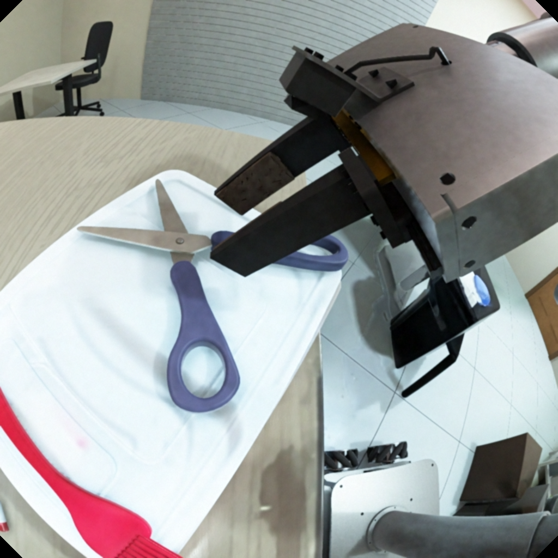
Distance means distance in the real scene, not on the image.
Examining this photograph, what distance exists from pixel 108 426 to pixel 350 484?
2.811 feet

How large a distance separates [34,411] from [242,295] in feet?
0.450

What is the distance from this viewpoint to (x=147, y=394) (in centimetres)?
10.5

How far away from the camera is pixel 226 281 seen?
0.156 metres

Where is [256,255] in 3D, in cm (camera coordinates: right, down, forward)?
(-1.1, -1.2, 12.9)

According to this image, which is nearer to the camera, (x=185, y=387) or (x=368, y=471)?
(x=185, y=387)

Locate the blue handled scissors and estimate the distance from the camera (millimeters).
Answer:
(181,273), 135 millimeters

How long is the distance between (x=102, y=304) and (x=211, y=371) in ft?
0.237

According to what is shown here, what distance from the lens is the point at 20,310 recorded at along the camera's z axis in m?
0.099

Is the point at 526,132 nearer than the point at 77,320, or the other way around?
the point at 526,132

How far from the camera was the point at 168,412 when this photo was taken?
0.103m

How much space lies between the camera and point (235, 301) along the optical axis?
0.149 meters

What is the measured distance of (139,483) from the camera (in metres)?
0.080

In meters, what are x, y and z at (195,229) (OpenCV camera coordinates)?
(-0.058, -0.035, 0.175)

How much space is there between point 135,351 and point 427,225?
0.136 metres

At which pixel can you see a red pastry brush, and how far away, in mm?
[111,515], 60 mm

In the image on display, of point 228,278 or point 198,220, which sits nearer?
point 228,278

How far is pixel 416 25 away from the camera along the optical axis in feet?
0.294

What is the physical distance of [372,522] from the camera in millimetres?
544
